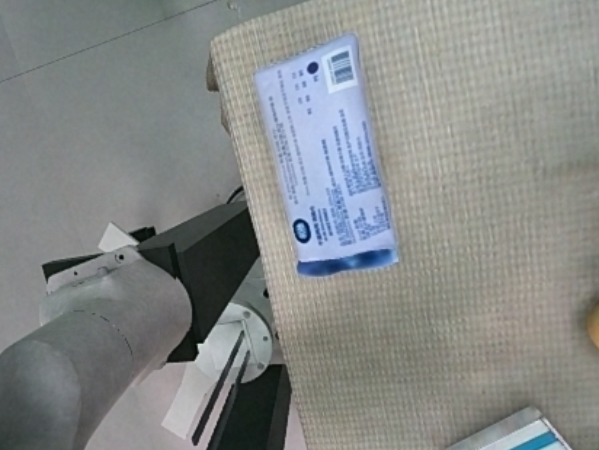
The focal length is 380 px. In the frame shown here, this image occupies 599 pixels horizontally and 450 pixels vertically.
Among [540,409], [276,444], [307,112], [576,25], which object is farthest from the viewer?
[276,444]

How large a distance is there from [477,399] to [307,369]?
218 millimetres

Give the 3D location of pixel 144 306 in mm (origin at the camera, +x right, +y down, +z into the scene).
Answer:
(-185, 97, 420)

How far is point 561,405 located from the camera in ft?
1.691

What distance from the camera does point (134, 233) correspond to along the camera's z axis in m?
1.108

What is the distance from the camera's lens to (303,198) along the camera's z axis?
15.24 inches

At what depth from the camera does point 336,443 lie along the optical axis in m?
0.544

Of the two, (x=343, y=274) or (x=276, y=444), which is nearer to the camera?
(x=343, y=274)

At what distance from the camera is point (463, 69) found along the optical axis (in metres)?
0.455

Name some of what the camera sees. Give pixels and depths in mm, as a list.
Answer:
- tissue pack (351, 184): 373 mm

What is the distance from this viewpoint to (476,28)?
0.447 meters

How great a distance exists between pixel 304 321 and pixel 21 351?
1.095 feet

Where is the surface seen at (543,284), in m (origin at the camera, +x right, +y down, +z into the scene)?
(0.277, 0.072, 0.491)

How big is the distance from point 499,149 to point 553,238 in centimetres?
11.9

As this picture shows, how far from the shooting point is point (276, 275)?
1.659 ft

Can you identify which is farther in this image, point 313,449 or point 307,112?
point 313,449

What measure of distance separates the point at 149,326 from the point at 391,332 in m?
0.308

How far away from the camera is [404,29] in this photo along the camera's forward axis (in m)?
0.450
